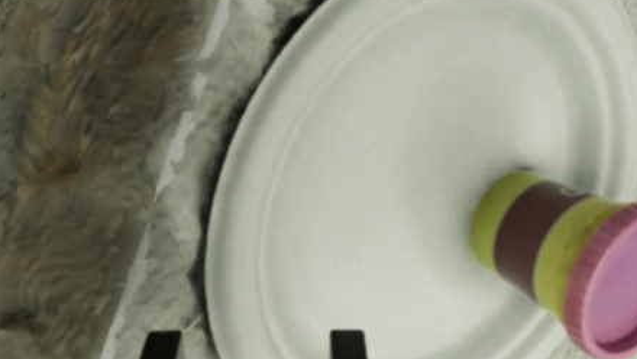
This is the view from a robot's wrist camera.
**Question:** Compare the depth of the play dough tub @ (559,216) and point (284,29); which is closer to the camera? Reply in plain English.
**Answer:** Point (284,29) is closer.

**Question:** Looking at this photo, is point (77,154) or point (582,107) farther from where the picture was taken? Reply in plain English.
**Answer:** Looks like point (582,107).

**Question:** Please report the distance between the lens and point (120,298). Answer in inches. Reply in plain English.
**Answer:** The depth is 8.9 inches.

